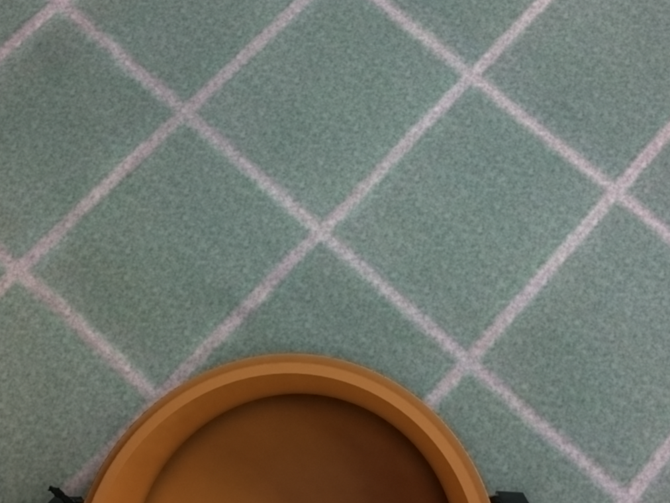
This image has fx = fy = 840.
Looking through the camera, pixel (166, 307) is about 16.8 centimetres away.
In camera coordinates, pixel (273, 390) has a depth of 14.2 centimetres.
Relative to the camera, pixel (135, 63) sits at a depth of 18.3 centimetres.
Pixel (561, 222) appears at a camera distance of 17.2 centimetres.
